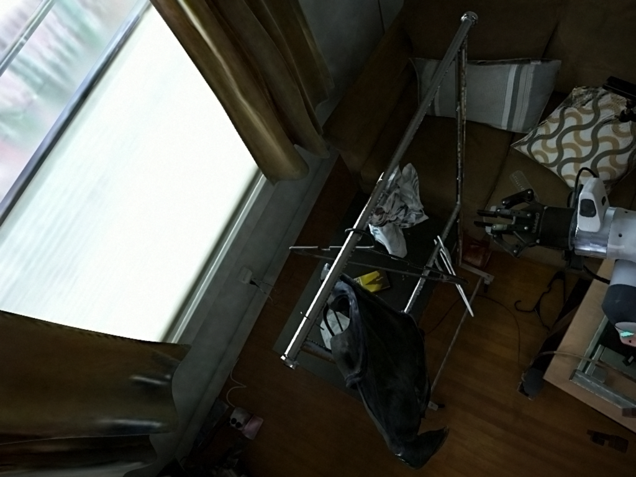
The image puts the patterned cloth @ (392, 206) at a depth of 0.84 meters.
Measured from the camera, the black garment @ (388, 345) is 1.14 meters away.
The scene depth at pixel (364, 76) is 2.08 meters.
